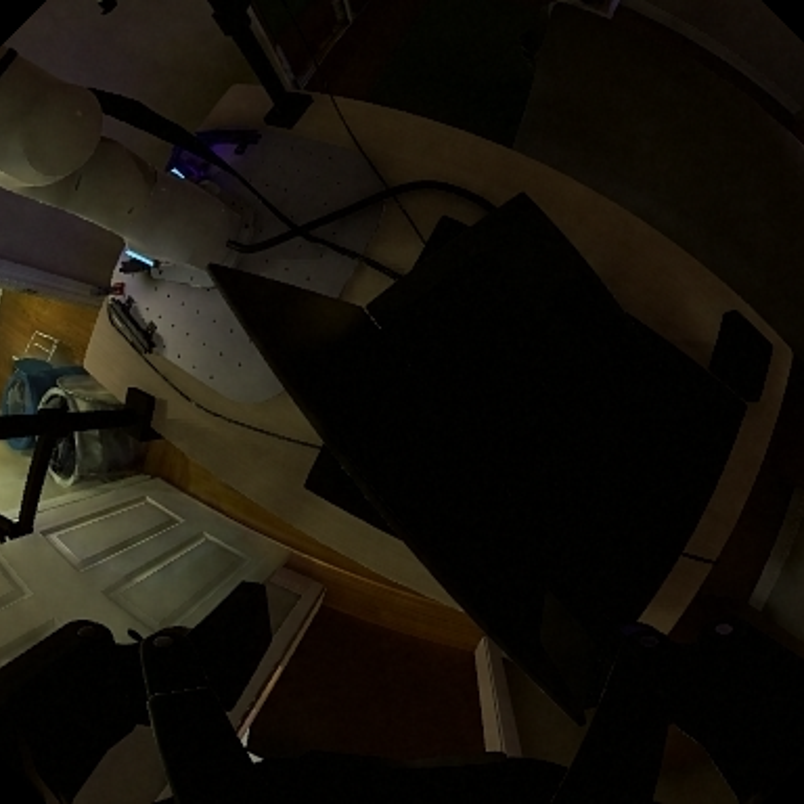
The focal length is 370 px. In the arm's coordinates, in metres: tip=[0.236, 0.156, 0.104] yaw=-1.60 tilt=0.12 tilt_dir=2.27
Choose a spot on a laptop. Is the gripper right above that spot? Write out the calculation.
Laptop: at (530, 361)
Going straight down, the gripper lands at: (413, 551)
Gap right in the image ≈ 0.106 m
Gap up in the image ≈ 0.103 m
Image right, in the arm's axes = (cos(yaw), sin(yaw)) = (cos(-1.60), sin(-1.60)) = (-0.029, -1.000)
Image up, in the arm's axes = (-sin(yaw), cos(yaw)) = (1.000, -0.029)
Move = gap right * image right + gap up * image up = 0.106 * (-0.029, -1.000) + 0.103 * (1.000, -0.029) = (0.100, -0.109) m
New position = tip + move = (0.236, 0.156) + (0.100, -0.109) = (0.336, 0.047) m
Distance to move = sqrt(0.100^2 + (-0.109)^2) = 0.148 m
Lined up (within 0.02 m)? 0.148 >= 0.02, so no
